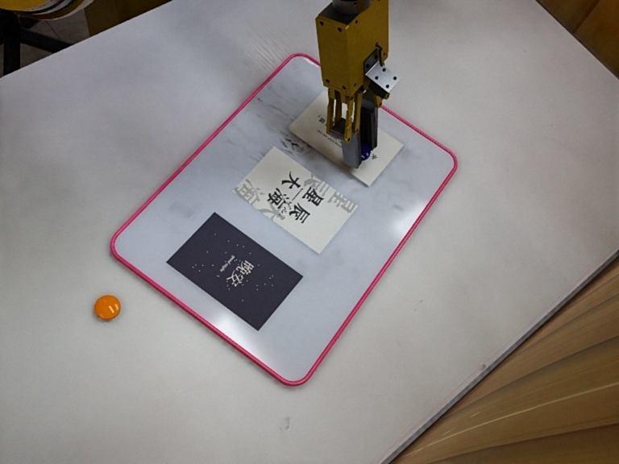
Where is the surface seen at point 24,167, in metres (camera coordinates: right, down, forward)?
(-0.367, -0.084, 0.825)

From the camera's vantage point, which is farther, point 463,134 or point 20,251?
point 463,134

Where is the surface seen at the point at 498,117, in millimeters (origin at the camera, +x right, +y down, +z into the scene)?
(291, -177, 986)

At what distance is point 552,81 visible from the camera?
1.035 m

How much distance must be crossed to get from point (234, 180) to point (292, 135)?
0.362 feet

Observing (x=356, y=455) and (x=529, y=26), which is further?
(x=529, y=26)

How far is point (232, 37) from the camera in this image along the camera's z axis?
96.7cm

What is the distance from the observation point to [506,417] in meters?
0.480

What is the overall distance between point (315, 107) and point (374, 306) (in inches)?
11.98

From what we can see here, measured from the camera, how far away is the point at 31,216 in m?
0.800

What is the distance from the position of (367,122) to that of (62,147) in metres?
0.404

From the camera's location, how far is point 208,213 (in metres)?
0.831

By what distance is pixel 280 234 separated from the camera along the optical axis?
83.6cm

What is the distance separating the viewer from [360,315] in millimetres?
815

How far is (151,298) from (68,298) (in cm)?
9.6

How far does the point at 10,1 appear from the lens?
41.7cm

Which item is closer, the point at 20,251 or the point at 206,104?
the point at 20,251
